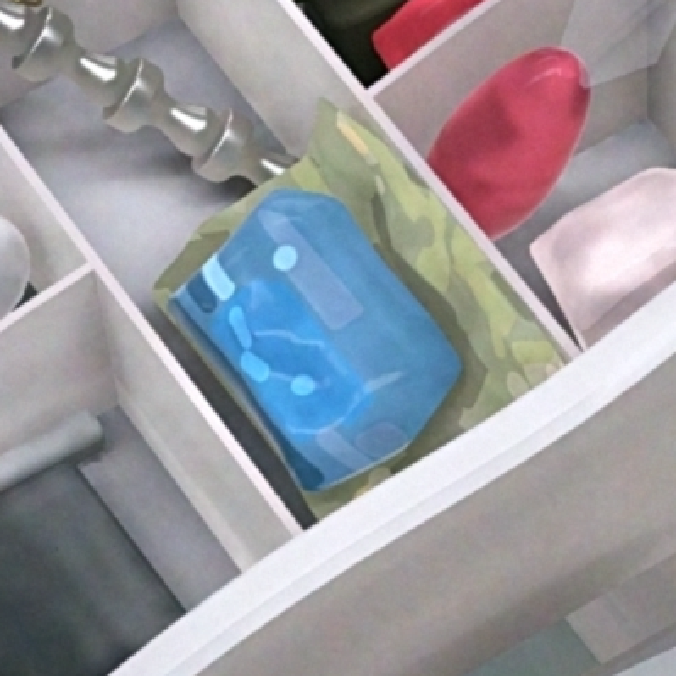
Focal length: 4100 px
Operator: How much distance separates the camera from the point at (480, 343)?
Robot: It's roughly 0.563 m from the lens.
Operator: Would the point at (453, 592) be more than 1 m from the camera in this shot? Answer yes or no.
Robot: No.
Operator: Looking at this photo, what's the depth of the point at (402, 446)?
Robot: Roughly 0.564 m.
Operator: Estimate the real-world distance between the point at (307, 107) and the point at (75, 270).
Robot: The distance is about 0.046 m.
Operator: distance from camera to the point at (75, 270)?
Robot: I'd estimate 0.577 m.
